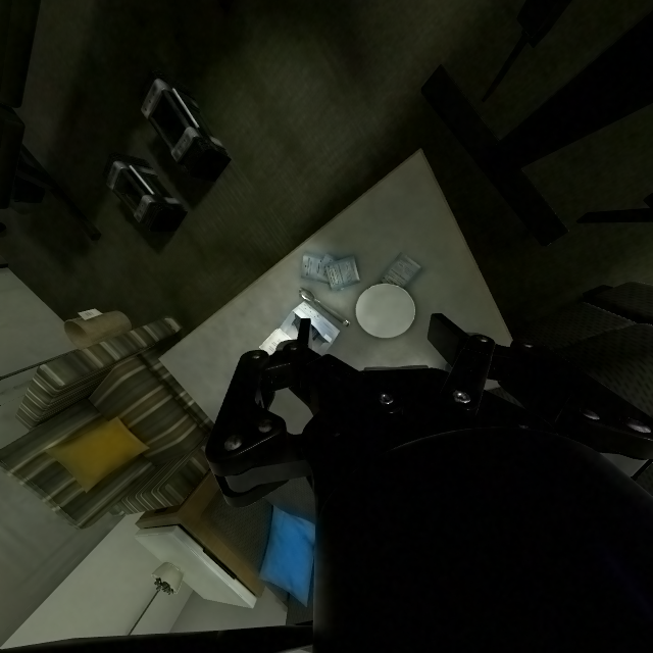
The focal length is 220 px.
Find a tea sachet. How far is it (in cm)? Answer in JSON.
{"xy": [339, 279], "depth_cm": 54.8}
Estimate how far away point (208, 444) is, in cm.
6.8
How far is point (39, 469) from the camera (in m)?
1.102
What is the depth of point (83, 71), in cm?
99.8
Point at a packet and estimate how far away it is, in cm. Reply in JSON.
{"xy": [402, 273], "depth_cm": 50.4}
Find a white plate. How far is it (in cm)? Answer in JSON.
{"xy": [393, 302], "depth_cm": 53.4}
